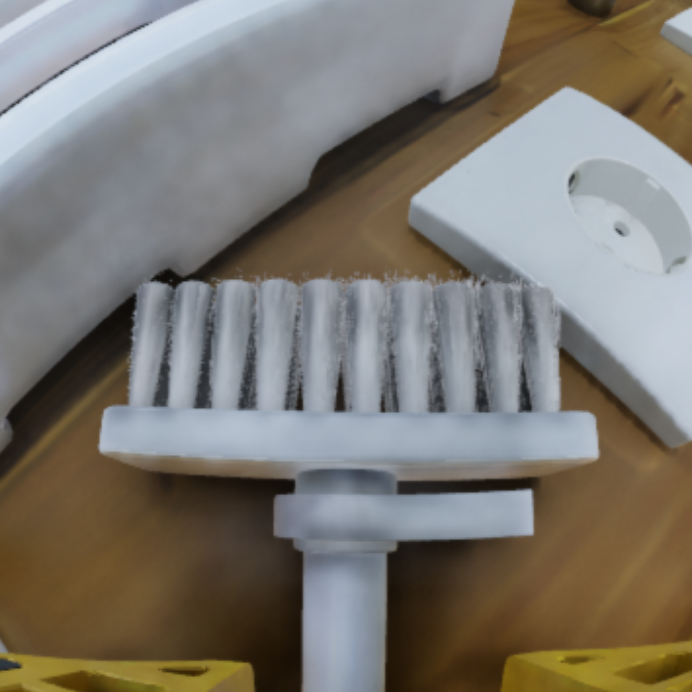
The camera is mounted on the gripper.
Input: Please report the distance between the lens and the point at (x=276, y=616). Give it in millimetres. Just the number.
Output: 76
Input: how far away is the white socket plate @ (x=632, y=270) from the camera in this shot
Give it in millimetres. Just the number.
Output: 94
Input: What's the distance between the white socket plate @ (x=632, y=270) and the point at (x=395, y=315)? Give it in millimetres. Just the number.
Output: 63
